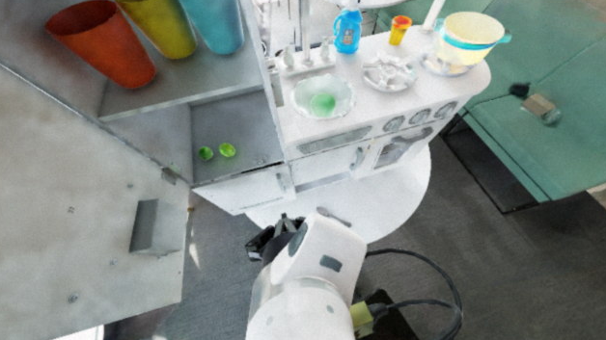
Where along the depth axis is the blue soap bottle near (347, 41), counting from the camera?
Approx. 511 mm.
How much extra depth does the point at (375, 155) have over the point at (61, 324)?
Approx. 429 mm.
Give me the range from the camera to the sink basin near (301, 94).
Approx. 519 mm.
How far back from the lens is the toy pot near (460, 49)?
Approx. 433 mm.
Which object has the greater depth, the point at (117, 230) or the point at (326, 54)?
The point at (326, 54).
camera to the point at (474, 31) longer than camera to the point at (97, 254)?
Yes.
